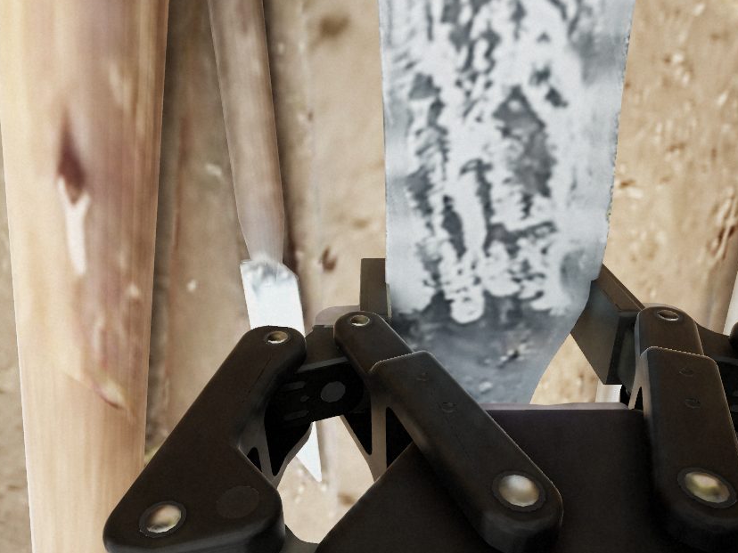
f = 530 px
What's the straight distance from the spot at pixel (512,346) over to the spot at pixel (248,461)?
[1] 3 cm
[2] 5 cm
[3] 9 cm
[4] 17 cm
3
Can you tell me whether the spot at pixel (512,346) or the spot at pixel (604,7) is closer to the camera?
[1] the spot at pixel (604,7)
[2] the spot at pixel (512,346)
1
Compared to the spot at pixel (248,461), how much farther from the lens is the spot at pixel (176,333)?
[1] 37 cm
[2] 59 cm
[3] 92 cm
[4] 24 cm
4
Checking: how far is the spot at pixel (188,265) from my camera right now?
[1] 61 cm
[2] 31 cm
2
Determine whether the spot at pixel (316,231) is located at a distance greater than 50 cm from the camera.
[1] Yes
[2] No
2
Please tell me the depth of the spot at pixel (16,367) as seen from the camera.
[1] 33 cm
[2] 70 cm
1
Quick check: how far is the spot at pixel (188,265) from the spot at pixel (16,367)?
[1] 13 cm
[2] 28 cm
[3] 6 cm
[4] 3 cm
1
